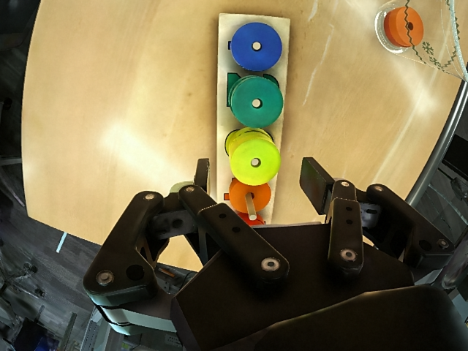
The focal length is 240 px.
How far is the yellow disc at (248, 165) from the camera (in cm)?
17.4
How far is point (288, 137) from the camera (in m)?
0.210
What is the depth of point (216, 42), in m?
0.170
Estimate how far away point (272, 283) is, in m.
0.061
